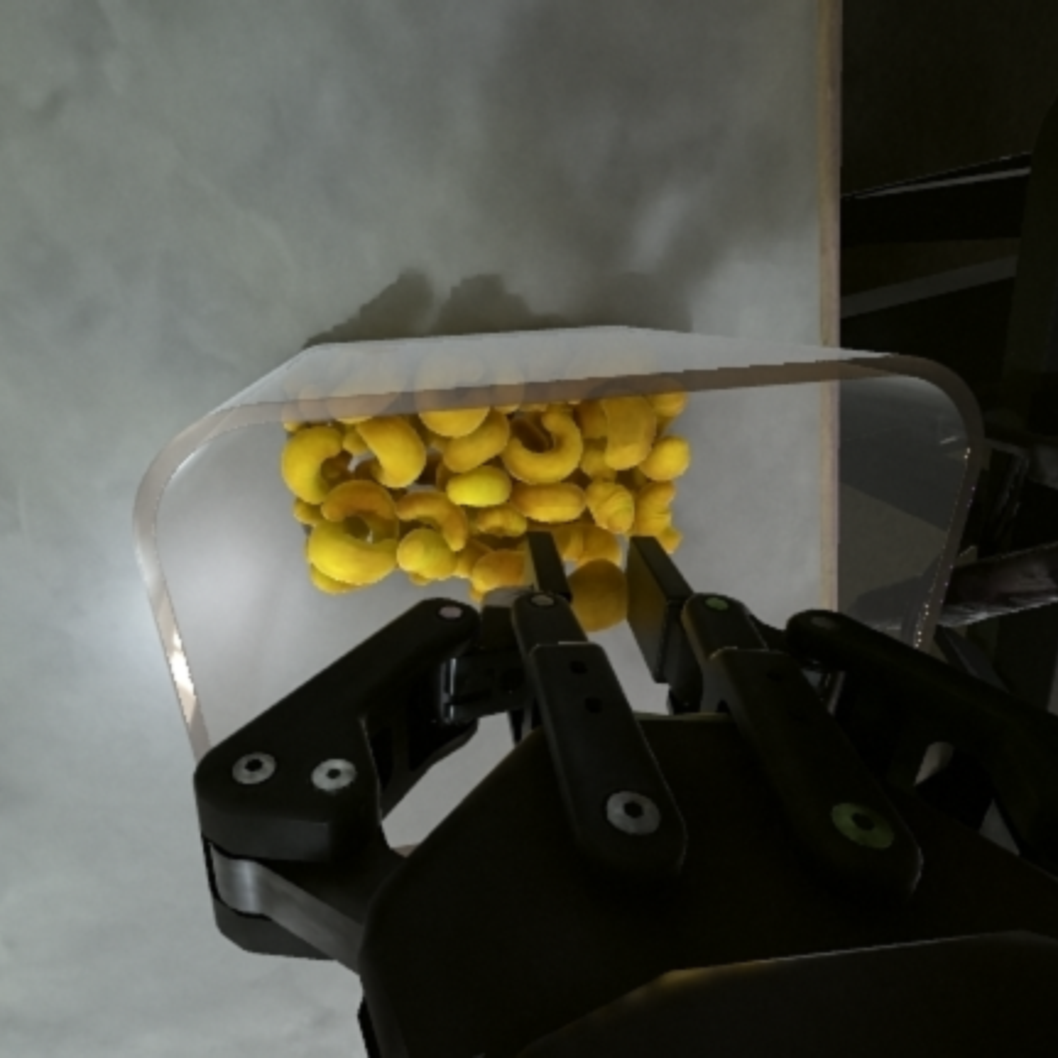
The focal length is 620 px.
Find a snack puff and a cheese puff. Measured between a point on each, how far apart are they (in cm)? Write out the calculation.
Snack puff: at (300, 466), depth ≈ 21.0 cm
Cheese puff: at (432, 500), depth ≈ 22.2 cm
Gap in the image plane ≈ 4.5 cm
Depth gap = 22.2 − 21.0 = 1.2 cm
Distance = √(gap in the image plane² + depth gap²) = √(4.5² + 1.2²) = 4.7 cm
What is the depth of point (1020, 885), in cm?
7.0
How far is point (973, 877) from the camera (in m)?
0.071
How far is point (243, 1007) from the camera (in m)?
0.375
